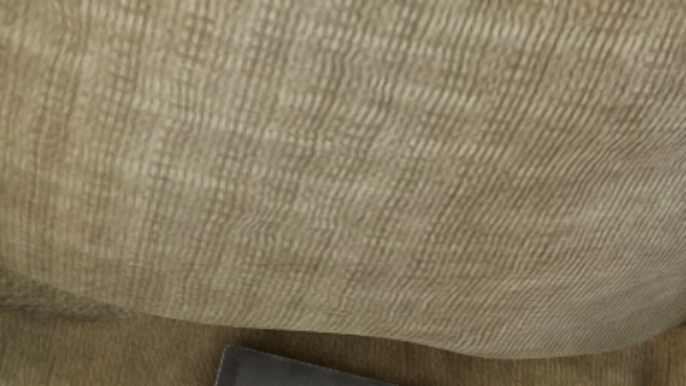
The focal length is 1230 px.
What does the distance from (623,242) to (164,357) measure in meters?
0.284

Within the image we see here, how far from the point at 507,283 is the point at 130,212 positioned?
183mm

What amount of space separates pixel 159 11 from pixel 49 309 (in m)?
0.282

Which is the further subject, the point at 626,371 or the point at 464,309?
the point at 626,371

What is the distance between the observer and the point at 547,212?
21.42 inches

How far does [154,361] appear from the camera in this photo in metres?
0.718

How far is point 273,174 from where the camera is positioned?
0.518 meters

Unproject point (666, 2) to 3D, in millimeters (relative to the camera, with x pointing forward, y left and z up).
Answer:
(454, -118, 70)

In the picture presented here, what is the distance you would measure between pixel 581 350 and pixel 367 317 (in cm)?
14.4

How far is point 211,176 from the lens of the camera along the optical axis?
51.9cm

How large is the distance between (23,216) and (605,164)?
0.258 metres

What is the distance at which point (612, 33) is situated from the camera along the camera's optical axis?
463 millimetres

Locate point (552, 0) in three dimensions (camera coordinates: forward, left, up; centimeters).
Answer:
(45.5, -7.7, 7.0)

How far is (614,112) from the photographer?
49.1 centimetres

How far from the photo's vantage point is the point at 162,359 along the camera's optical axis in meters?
0.720

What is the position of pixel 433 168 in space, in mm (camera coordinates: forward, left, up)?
(513, -37, 10)

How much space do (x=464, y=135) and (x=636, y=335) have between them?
10.13 inches

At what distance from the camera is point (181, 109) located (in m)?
0.491

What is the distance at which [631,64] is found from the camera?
0.473m
